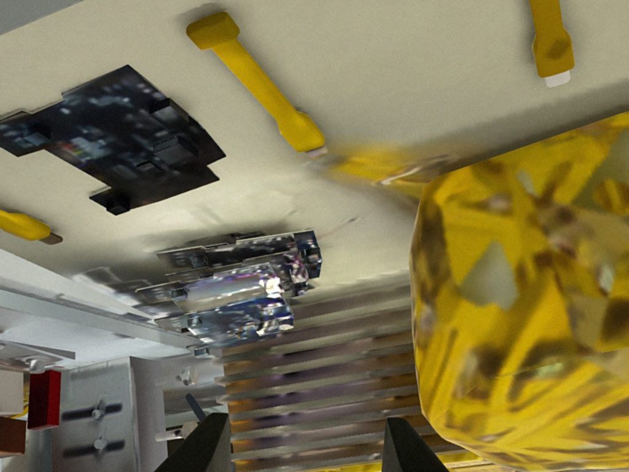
**I need to know if the black circuit board at [132, 137] is closer than 10 cm to the camera.
(A) No
(B) Yes**
A

**So which is further, the yellow flat cable at [550, 53] or the surface at [453, 305]?
(A) the yellow flat cable at [550, 53]
(B) the surface at [453, 305]**
B

**Is the surface at [429, 248] less than 60 cm out from the lens?
(A) Yes
(B) No**
A

**Is the surface at [532, 416] or is the surface at [16, 437] the farther one from the camera?
(A) the surface at [532, 416]
(B) the surface at [16, 437]**
B

